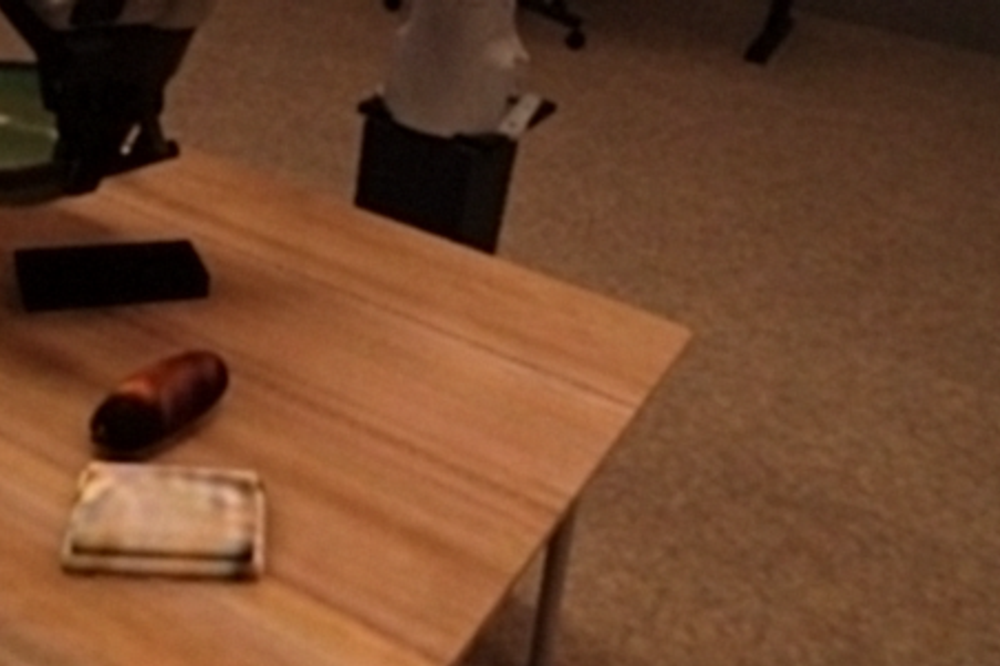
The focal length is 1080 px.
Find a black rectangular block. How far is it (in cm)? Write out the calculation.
Position in the image: (155, 262)
Opposite edges: (18, 281), (206, 269)
Size in the image = √((206 − 18)² + (281 − 269)²) = 188 px
Real size ≈ 13.8 cm
Depth = focal length × real size / size in the image = 1080 × 13.8 / 188 = 79.3 cm
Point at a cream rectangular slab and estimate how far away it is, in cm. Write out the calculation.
Position in the image: (184, 527)
Opposite edges: (70, 517), (263, 525)
Size in the image = √((263 − 70)² + (525 − 517)²) = 193 px
Real size ≈ 10.5 cm
Depth = focal length × real size / size in the image = 1080 × 10.5 / 193 = 58.8 cm
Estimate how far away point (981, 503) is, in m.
1.550
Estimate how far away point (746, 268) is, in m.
2.126
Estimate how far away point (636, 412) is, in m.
0.788
